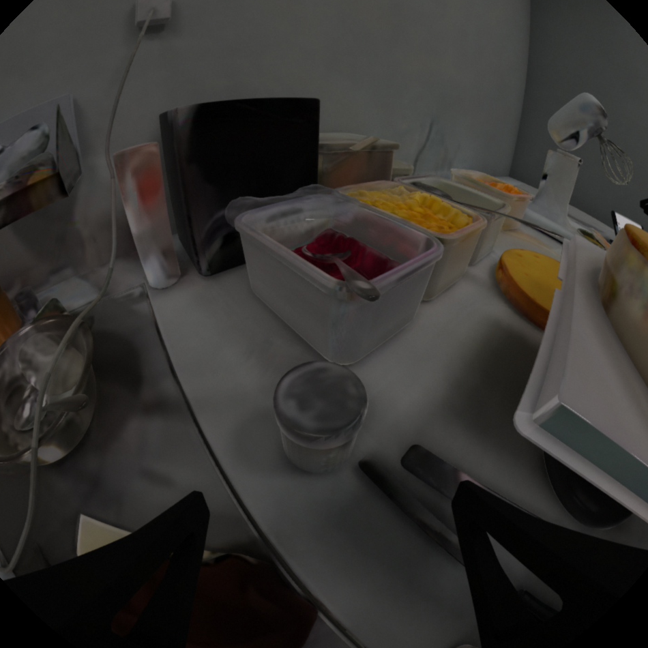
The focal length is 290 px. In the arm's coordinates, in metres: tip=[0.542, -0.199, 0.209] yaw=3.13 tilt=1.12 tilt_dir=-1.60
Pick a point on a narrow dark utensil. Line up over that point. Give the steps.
Narrow dark utensil: pixel (429, 524)
Spot straight below the gripper: (320, 537)
Offset right in the picture ≈ 0.078 m
Offset up in the picture ≈ 0.003 m
Picture right, in the arm's axes = (cos(yaw), sin(yaw)) = (cos(3.13), sin(3.13)) = (-1.000, 0.012)
Picture up, in the arm's axes = (-sin(yaw), cos(yaw)) = (-0.012, -1.000)
Move = offset right · picture right + offset up · picture up = 0.078 · (-1.000, 0.012) + 0.003 · (-0.012, -1.000) = (-0.078, -0.002) m
New position = tip + move = (0.542, -0.199) + (-0.078, -0.002) = (0.464, -0.201) m
Distance to move = √((-0.078)² + (-0.002)²) = 0.078 m
Lined up before the move (within 0.02 m)? 0.078 ≥ 0.02, so no
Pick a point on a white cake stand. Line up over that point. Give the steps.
White cake stand: pixel (567, 387)
Spot straight below the gripper: (320, 537)
Offset right in the picture ≈ 0.098 m
Offset up in the picture ≈ 0.026 m
Picture right, in the arm's axes = (cos(yaw), sin(yaw)) = (cos(3.13), sin(3.13)) = (-1.000, 0.012)
Picture up, in the arm's axes = (-sin(yaw), cos(yaw)) = (-0.012, -1.000)
Move = offset right · picture right + offset up · picture up = 0.098 · (-1.000, 0.012) + 0.026 · (-0.012, -1.000) = (-0.098, -0.025) m
New position = tip + move = (0.542, -0.199) + (-0.098, -0.025) = (0.444, -0.224) m
Distance to move = √((-0.098)² + (-0.025)²) = 0.101 m
Lined up before the move (within 0.02 m)? 0.101 ≥ 0.02, so no
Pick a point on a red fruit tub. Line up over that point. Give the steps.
Red fruit tub: pixel (315, 210)
Spot straight below the gripper: (320, 537)
Offset right in the picture ≈ -0.009 m
Offset up in the picture ≈ 0.292 m
Picture right, in the arm's axes = (cos(yaw), sin(yaw)) = (cos(3.13), sin(3.13)) = (-1.000, 0.012)
Picture up, in the arm's axes = (-sin(yaw), cos(yaw)) = (-0.012, -1.000)
Move = offset right · picture right + offset up · picture up = -0.009 · (-1.000, 0.012) + 0.292 · (-0.012, -1.000) = (0.005, -0.292) m
New position = tip + move = (0.542, -0.199) + (0.005, -0.292) = (0.547, -0.491) m
Distance to move = √(0.005² + (-0.292)²) = 0.292 m
Lined up before the move (within 0.02 m)? 0.292 ≥ 0.02, so no
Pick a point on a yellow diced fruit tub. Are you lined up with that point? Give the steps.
Yellow diced fruit tub: pixel (454, 259)
Spot straight below the gripper: (320, 537)
Offset right in the picture ≈ 0.174 m
Offset up in the picture ≈ 0.288 m
Picture right, in the arm's axes = (cos(yaw), sin(yaw)) = (cos(3.13), sin(3.13)) = (-1.000, 0.012)
Picture up, in the arm's axes = (-sin(yaw), cos(yaw)) = (-0.012, -1.000)
Move = offset right · picture right + offset up · picture up = 0.174 · (-1.000, 0.012) + 0.288 · (-0.012, -1.000) = (-0.177, -0.286) m
New position = tip + move = (0.542, -0.199) + (-0.177, -0.286) = (0.365, -0.485) m
Distance to move = √((-0.177)² + (-0.286)²) = 0.336 m
Lined up (within 0.02 m)? 0.336 ≥ 0.02, so no
